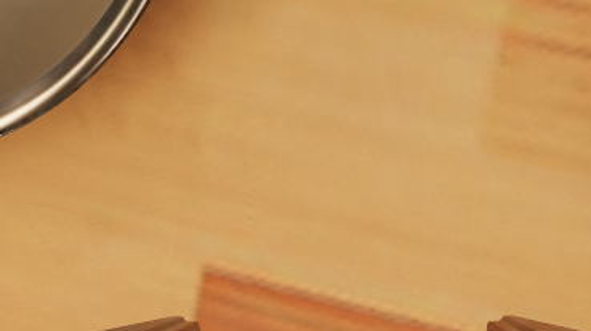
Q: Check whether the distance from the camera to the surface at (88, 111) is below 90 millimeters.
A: no
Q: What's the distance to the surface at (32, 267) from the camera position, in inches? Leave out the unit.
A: 7.8
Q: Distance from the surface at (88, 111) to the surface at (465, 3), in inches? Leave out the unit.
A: 2.5
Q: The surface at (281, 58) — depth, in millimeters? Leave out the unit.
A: 180
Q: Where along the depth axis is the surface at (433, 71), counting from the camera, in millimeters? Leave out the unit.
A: 174
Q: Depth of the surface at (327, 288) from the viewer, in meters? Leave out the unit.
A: 0.183
